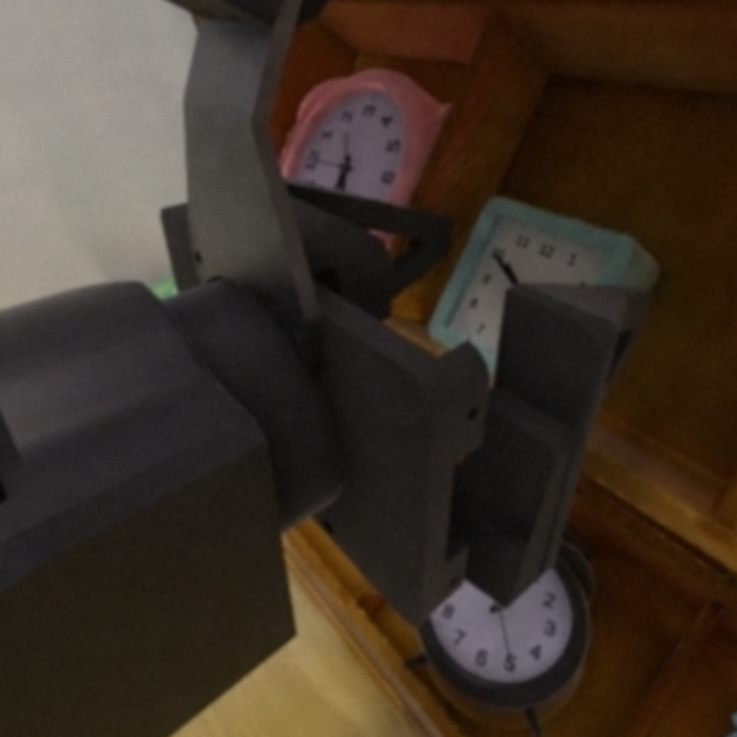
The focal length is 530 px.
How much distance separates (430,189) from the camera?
7.70 inches

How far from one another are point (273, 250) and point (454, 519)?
71 mm

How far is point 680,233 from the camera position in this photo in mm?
173

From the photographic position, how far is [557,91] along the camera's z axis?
0.205m

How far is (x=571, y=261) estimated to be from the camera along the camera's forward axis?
0.567 feet

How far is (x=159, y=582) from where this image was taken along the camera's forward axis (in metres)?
0.077

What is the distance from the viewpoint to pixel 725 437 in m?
0.162

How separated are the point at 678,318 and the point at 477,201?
0.090m

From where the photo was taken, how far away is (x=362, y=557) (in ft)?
0.399

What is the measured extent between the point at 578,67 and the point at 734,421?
140 mm

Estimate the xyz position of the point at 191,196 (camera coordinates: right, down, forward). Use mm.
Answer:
(-36, -37, 108)

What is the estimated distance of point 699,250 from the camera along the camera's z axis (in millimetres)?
169

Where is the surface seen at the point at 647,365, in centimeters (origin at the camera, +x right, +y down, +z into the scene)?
(9.7, -0.4, 17.8)

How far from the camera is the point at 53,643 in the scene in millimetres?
70

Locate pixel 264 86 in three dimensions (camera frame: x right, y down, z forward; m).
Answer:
(-0.015, -0.044, 0.077)

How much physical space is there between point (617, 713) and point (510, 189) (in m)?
0.263

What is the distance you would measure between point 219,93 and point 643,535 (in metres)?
0.311

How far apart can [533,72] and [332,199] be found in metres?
0.112
